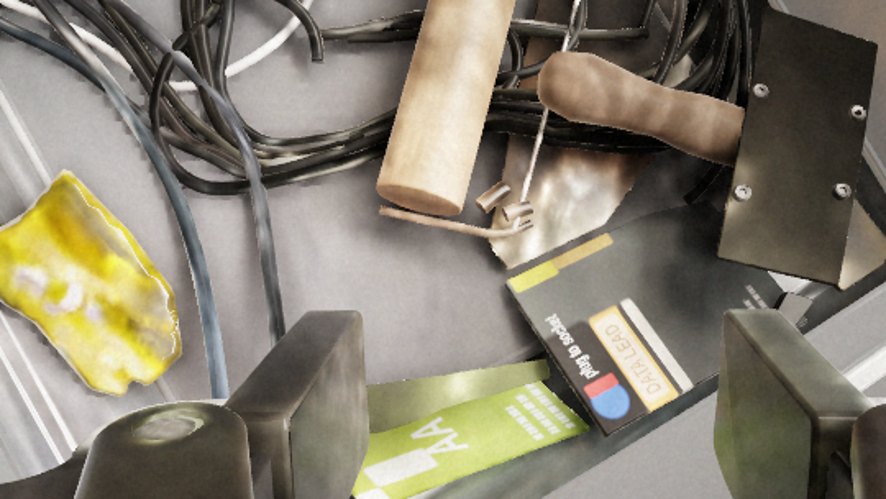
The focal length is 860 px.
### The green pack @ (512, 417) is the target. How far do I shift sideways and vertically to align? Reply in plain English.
Along its own axes, the gripper should go toward the green pack @ (512, 417) by 7 mm left and 94 mm down.

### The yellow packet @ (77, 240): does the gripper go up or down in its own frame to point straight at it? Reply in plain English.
To aim directly at the yellow packet @ (77, 240), the end effector must shift, in its own frame, down.

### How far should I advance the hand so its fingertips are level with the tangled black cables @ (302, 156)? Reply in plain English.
The remaining forward travel before the fingers are even with the tangled black cables @ (302, 156) is 229 mm.

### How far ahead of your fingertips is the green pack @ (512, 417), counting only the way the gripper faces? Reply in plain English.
Measured along the approach axis, the fingertips are short of the green pack @ (512, 417) by 198 mm.

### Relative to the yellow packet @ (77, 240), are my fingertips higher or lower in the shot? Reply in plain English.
In the shot, the fingertips appear lower than the yellow packet @ (77, 240).

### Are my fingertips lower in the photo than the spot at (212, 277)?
Yes.

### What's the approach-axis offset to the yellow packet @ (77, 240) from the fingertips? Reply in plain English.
Depth-wise, along the approach, the yellow packet lies in front of the fingers by 199 mm.

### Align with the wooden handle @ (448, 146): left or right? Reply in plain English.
To reach the wooden handle @ (448, 146), the hand has to go left.

